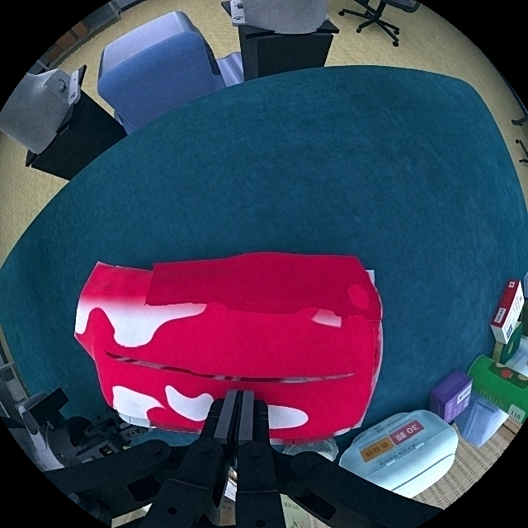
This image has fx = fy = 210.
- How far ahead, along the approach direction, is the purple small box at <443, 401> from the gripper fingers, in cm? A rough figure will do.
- approx. 8 centimetres
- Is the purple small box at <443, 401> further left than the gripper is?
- no
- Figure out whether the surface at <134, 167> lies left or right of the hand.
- left
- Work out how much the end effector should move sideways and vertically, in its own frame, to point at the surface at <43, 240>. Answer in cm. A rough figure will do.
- 36 centimetres left, 11 centimetres up
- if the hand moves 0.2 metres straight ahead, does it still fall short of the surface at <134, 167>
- no
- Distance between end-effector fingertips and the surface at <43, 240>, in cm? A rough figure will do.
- approx. 39 centimetres
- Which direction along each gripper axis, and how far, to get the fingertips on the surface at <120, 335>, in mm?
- 83 millimetres left, 27 millimetres up, 23 millimetres forward
